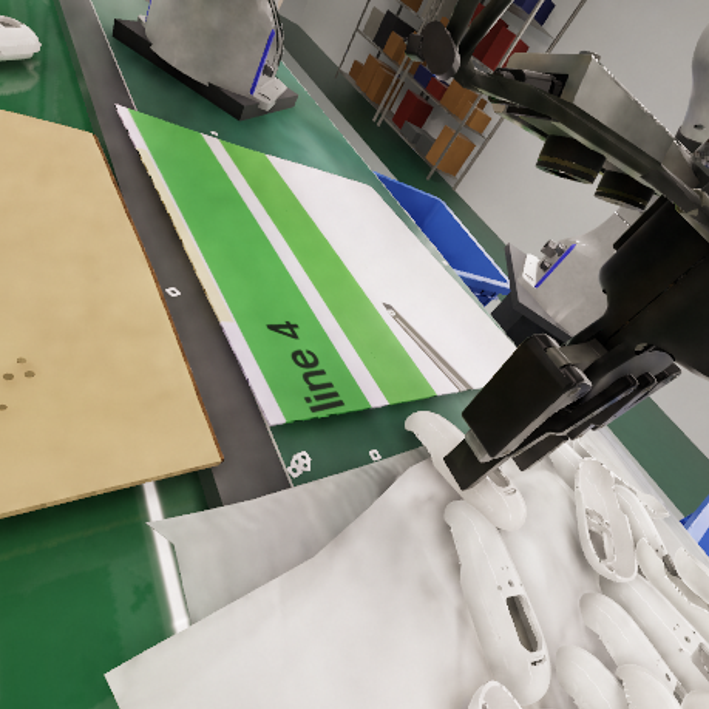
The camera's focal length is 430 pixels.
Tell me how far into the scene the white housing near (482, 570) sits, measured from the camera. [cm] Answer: Depth: 22.4 cm.
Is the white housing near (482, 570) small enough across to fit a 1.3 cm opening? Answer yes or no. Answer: No.
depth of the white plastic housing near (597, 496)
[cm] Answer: Estimated at 33.5 cm.
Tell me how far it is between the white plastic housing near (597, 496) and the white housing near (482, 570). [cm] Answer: Best guess: 16.3 cm.
